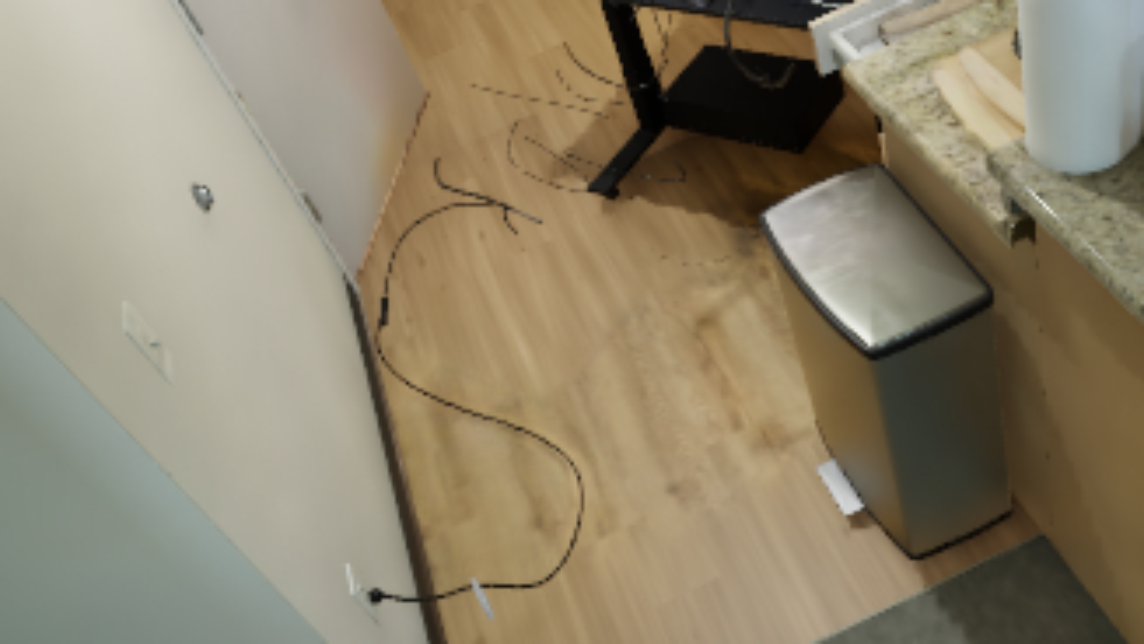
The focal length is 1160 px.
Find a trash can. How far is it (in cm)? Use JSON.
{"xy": [886, 421], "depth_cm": 197.9}
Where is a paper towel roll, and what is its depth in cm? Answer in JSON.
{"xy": [1107, 54], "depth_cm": 140.5}
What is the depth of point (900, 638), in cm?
217.7
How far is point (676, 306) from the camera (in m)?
2.954
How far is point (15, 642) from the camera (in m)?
1.534
